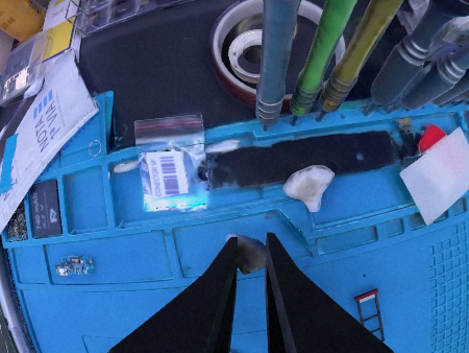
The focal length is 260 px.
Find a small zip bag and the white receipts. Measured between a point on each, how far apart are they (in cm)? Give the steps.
Small zip bag: pixel (159, 165), depth ≈ 14.8 cm
White receipts: pixel (54, 114), depth ≈ 15.6 cm
Difference in the image plane ≈ 10.4 cm
Depth difference = 15.6 - 14.8 = 0.8 cm
Straight-line distance = √(difference in the image plane² + depth difference²) = √(10.4² + 0.8²) = 10.4 cm
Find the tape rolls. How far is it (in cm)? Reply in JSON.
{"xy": [242, 90], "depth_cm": 14.6}
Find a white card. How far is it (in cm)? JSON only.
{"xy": [453, 153], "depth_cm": 14.0}
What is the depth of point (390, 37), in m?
0.17
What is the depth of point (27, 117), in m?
0.16
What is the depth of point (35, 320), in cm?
14.5
